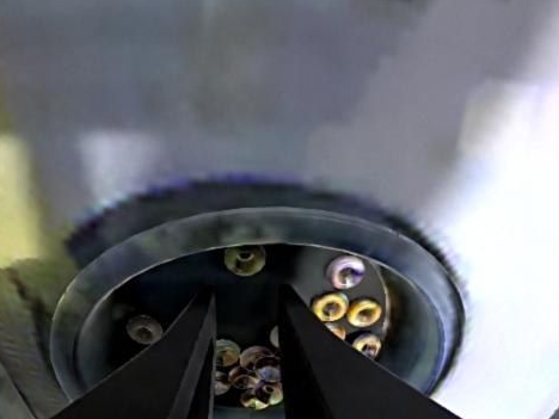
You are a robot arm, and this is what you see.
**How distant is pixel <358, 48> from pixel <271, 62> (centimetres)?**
Roughly 1.6 cm in a straight line.

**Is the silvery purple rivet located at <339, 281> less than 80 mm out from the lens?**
no

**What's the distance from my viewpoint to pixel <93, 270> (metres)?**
It's roughly 0.081 m from the lens.

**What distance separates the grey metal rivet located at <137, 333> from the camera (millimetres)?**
I'd estimate 122 mm.

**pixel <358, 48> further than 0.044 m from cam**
yes

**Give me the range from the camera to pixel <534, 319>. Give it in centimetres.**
Roughly 11.0 cm.

